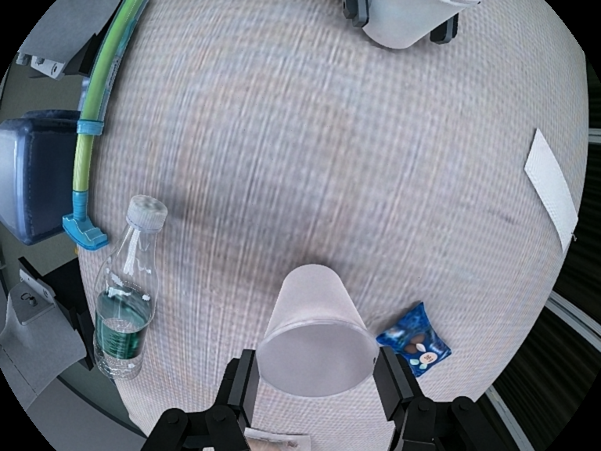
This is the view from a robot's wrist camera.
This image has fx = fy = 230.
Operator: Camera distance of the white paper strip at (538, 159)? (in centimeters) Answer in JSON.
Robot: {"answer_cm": 15.4}
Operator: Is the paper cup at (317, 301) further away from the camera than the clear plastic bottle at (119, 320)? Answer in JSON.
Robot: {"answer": false}
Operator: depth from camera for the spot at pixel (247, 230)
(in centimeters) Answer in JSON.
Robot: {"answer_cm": 18.2}
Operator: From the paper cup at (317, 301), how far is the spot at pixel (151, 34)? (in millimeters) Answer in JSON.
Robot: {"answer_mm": 273}
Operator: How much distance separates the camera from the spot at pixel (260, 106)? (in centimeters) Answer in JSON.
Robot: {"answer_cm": 15.7}
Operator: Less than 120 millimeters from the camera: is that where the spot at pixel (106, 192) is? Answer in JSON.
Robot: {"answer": false}
